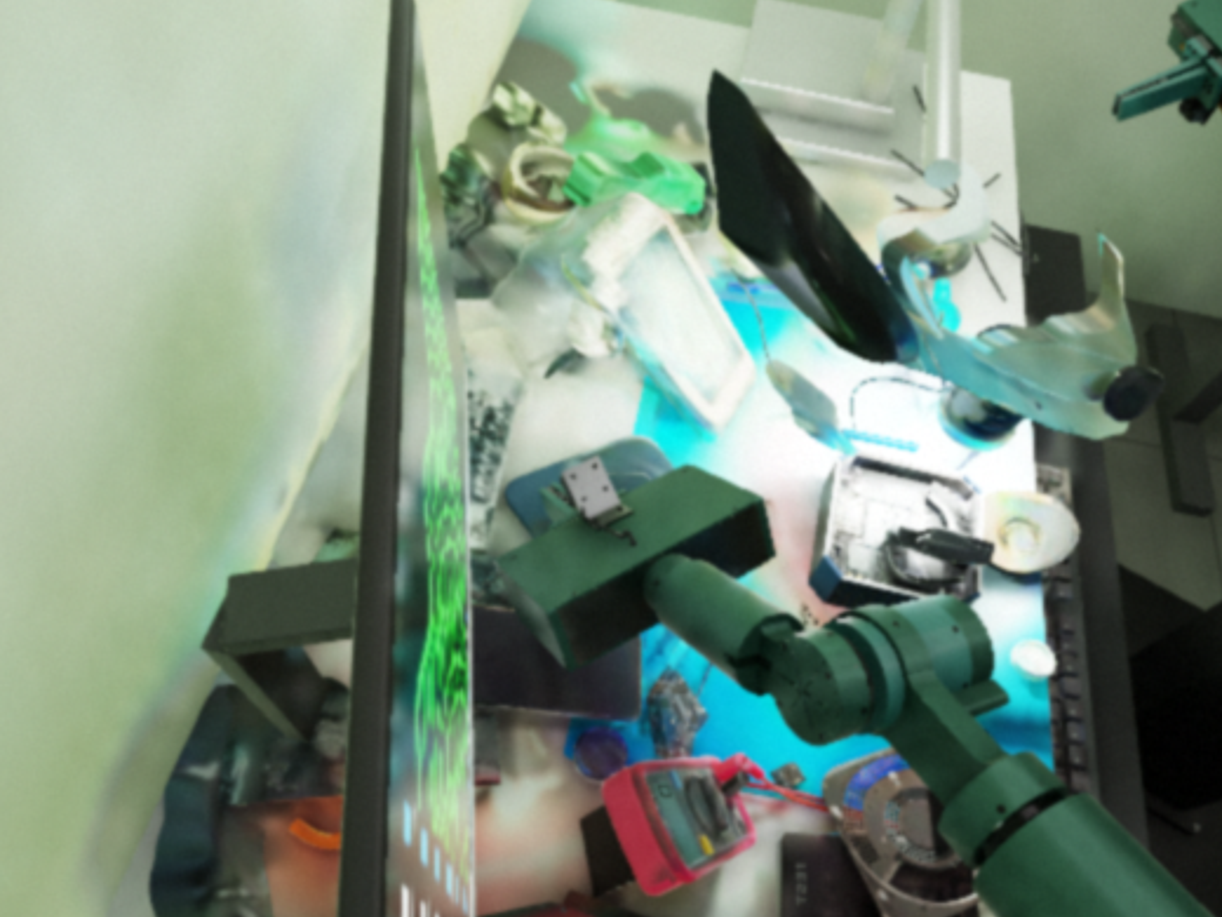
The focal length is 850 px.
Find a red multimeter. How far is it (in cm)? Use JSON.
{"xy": [703, 824], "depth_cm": 51.1}
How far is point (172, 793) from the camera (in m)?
0.558
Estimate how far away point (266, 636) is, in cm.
42.1
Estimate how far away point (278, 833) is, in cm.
55.7
